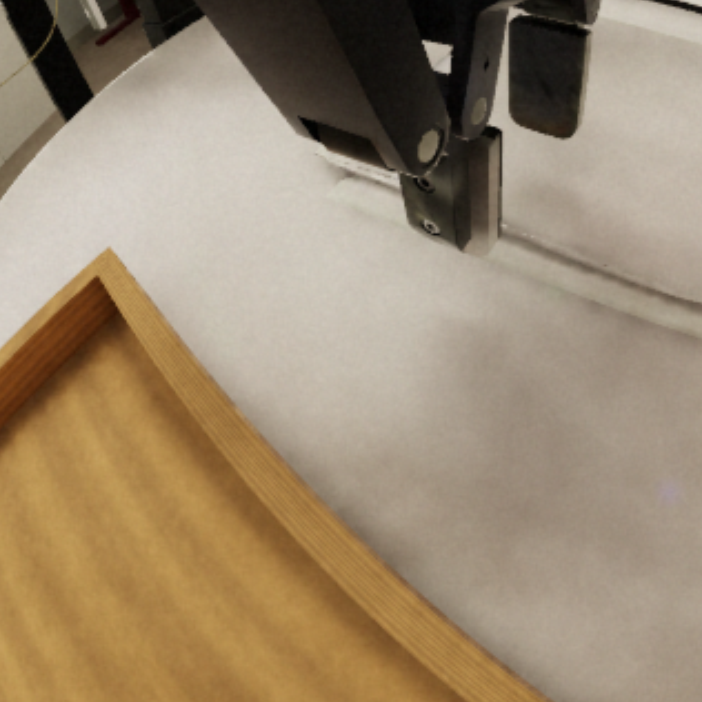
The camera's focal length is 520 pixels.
* **camera-to-wooden tray wall at pixel (198, 394) distance:** 4.4 inches
* **point (107, 118) z distance from camera:** 10.0 inches
* **point (469, 129) to point (74, 625) straight line:** 5.7 inches
* **camera depth of point (469, 129):** 3.3 inches
* **Euclidean distance point (418, 560) to the wooden tray wall at pixel (198, 394):** 2.4 inches
* **measured depth of point (418, 560):** 4.2 inches
